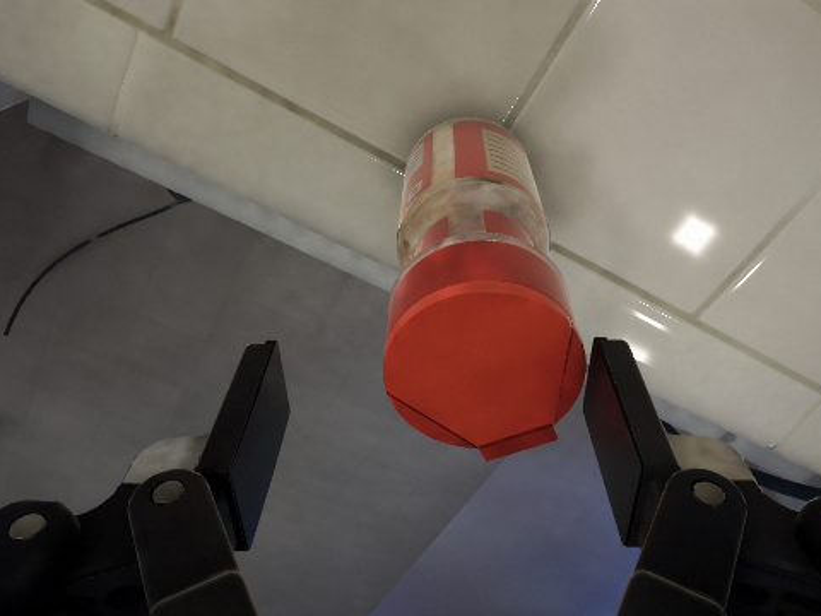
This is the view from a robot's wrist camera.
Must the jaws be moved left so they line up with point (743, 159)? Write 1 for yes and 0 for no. 0
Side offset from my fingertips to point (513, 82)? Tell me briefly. 26 mm right.
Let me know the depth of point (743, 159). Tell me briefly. Roughly 230 mm.
